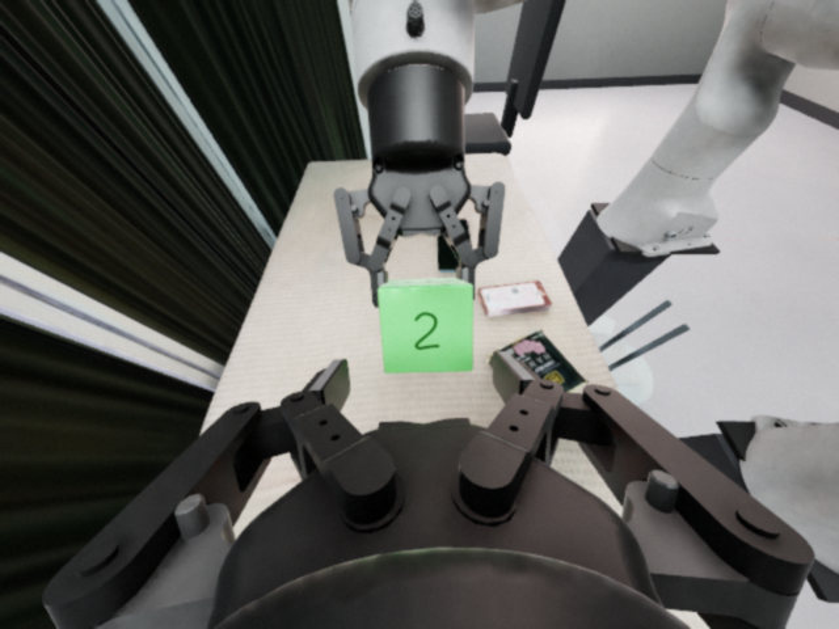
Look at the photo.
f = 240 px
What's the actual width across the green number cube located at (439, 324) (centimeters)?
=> About 7.0 cm
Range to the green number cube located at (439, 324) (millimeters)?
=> About 183 mm
